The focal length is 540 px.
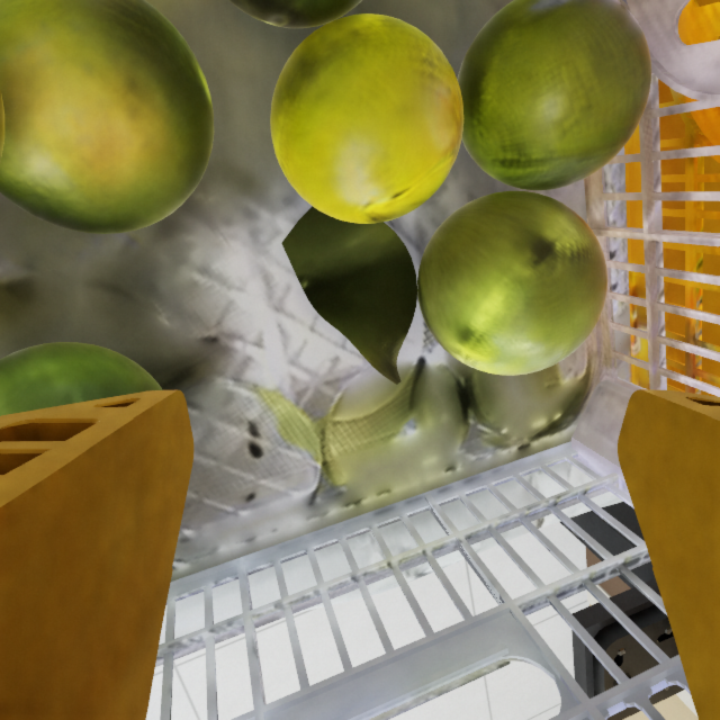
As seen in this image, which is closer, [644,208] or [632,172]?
[644,208]

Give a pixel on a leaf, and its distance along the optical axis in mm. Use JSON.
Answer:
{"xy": [358, 293], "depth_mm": 200}

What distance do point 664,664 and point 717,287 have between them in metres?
0.136

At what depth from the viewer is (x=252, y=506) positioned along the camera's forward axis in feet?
0.693

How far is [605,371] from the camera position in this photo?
0.247 m

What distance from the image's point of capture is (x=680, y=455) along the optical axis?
3.11 inches

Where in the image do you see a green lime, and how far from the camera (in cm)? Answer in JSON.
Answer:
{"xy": [528, 284], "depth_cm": 15.4}

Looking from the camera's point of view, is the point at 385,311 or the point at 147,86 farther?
the point at 385,311

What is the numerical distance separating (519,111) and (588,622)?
0.292 m

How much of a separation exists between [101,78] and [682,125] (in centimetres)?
22.5

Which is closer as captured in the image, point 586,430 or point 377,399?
point 377,399

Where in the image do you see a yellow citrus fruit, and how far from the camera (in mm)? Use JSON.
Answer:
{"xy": [389, 78], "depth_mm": 133}

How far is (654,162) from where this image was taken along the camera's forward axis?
18.9cm

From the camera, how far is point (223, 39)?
0.166m

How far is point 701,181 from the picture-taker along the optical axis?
7.94 inches

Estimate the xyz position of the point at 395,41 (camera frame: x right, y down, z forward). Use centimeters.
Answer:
(0.9, -7.9, 13.5)

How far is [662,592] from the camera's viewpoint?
0.084 m

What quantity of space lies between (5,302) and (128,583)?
0.134 m

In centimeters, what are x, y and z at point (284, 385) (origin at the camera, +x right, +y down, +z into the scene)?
(-2.8, 0.9, 20.2)

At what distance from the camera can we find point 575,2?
147 millimetres
